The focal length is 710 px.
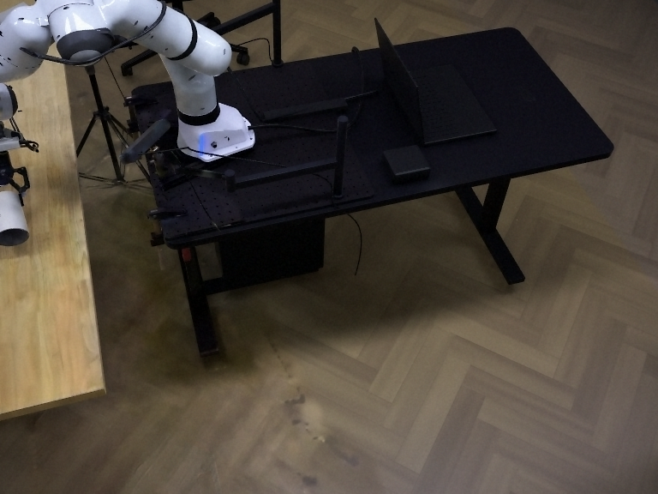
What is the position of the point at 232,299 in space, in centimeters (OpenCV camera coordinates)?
(-36.4, 19.9, 267.6)

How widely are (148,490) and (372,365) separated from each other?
850 mm

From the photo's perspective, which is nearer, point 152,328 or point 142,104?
point 142,104

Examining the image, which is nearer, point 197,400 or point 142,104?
point 142,104

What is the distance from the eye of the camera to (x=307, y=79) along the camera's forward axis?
2.34 m

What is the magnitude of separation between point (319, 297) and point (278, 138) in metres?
0.77

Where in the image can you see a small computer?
(396,159)

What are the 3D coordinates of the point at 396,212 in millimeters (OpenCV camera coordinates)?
(284, -147, 2994)

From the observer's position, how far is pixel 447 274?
2.79 metres

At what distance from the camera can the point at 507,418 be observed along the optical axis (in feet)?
7.90

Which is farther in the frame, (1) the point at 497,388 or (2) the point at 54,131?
(1) the point at 497,388

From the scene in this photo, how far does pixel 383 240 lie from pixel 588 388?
0.95 meters

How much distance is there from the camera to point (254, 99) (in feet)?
7.43

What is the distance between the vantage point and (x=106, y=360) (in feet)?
8.17

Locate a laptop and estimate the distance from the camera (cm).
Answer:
[433, 99], 228.7 cm

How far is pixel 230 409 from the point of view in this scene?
2390 millimetres

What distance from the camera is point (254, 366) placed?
2498 mm

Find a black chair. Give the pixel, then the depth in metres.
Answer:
(146, 56), 3.455 metres

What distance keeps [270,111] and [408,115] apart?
43.0 cm

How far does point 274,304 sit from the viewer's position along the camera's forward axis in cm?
267.1
